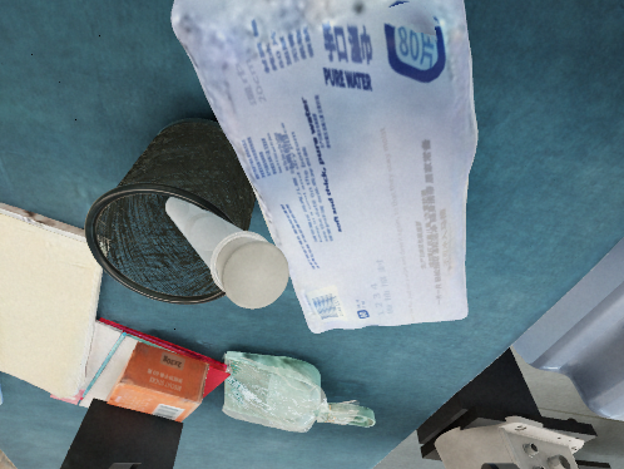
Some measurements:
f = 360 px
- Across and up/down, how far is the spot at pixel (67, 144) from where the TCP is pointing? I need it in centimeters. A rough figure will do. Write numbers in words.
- Left: eighteen centimetres, up: seven centimetres
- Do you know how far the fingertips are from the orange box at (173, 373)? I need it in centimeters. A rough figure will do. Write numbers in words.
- Thirty-five centimetres
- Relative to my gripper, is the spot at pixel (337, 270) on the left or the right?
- Right
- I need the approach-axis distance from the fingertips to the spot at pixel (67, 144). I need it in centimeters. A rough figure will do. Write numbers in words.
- Twenty-one centimetres
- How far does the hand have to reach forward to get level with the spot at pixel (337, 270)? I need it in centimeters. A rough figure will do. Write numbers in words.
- Twelve centimetres
